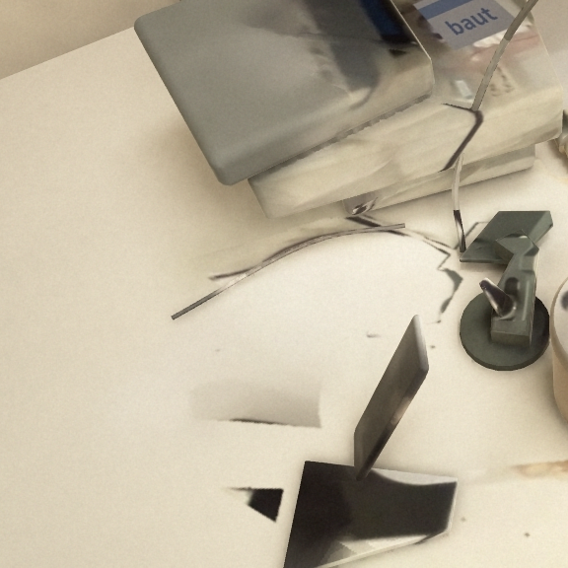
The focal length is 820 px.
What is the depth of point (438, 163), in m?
0.622
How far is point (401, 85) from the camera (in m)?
0.582
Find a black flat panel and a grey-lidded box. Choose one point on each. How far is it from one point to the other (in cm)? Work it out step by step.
Black flat panel: at (329, 522), depth ≈ 56.0 cm
Grey-lidded box: at (321, 79), depth ≈ 58.6 cm
Difference in the image plane ≈ 31.0 cm
Depth difference = 58.6 - 56.0 = 2.6 cm
Distance = √(difference in the image plane² + depth difference²) = √(31.0² + 2.6²) = 31.1 cm
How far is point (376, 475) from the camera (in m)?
0.571
